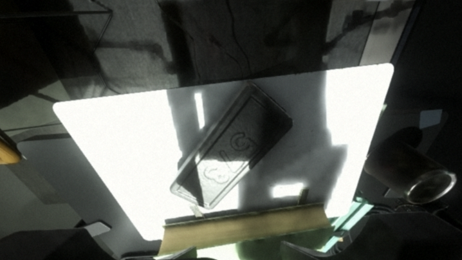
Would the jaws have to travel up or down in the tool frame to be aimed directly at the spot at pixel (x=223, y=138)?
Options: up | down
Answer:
up
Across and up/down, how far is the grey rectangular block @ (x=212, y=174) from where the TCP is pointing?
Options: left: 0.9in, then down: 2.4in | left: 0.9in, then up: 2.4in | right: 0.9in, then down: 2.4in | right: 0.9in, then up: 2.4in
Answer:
left: 0.9in, then up: 2.4in
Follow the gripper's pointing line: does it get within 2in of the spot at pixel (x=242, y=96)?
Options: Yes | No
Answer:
No
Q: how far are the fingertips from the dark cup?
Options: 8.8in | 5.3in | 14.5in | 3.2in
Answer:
8.8in
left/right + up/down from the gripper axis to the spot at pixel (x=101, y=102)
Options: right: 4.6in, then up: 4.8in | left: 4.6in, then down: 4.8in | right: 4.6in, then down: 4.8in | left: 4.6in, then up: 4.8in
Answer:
left: 4.6in, then up: 4.8in
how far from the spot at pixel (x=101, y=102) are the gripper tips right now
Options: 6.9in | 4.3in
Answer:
6.9in
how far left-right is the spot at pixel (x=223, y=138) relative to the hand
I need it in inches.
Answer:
left: 0.4in
